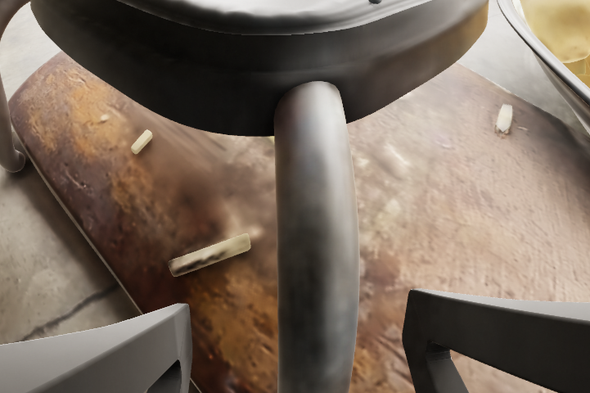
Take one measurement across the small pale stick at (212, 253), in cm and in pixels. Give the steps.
Physical size ≈ 4.3 cm
Opposite edges: (170, 269), (250, 240)
Size in pixels = sqrt((250 - 170)^2 + (269 - 240)^2) = 85 px
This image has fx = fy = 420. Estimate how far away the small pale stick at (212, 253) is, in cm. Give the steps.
Depth = focal length * physical size / size in pixels = 420 * 4.3 / 85 = 21.2 cm
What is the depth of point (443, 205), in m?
0.214
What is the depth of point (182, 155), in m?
0.241
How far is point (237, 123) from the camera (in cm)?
10.3
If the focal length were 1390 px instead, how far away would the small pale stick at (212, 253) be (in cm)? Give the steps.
Depth = focal length * physical size / size in pixels = 1390 * 4.3 / 85 = 70.3 cm
